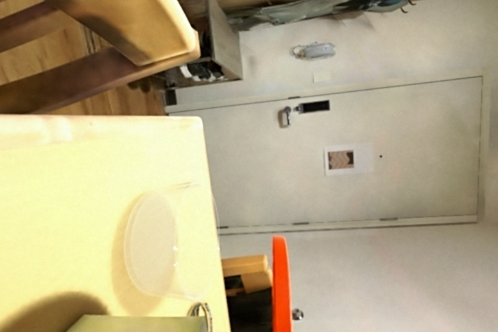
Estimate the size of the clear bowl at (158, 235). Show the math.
Real span ≈ 13.1 cm
Edge pixels: (171, 185), (171, 298)
Span in the image = 298 − 185 = 113 px
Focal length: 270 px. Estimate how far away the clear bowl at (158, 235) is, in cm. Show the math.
Depth = focal length × real span ÷ span in the image = 270 × 13.1 ÷ 113 = 31.3 cm
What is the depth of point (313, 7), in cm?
142.6
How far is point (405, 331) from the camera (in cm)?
110.0
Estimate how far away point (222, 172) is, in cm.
207.5
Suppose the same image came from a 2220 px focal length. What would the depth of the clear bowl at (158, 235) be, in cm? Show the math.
Depth = focal length × real span ÷ span in the image = 2220 × 13.1 ÷ 113 = 257.4 cm
